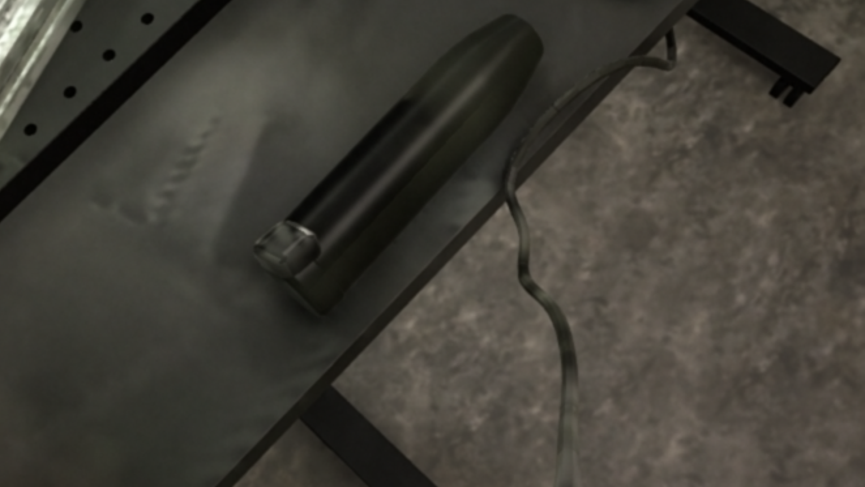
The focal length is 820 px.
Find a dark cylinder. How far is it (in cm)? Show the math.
Pixel: (384, 159)
Edges: (282, 288), (536, 31)
Apparent size = √((536 − 282)² + (288 − 31)²) = 361 px
True size ≈ 15.1 cm
Distance = focal length × true size ÷ apparent size = 820 × 15.1 ÷ 361 = 34.3 cm
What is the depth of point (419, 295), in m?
1.359
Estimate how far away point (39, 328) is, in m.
0.367
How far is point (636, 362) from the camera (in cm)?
127.8
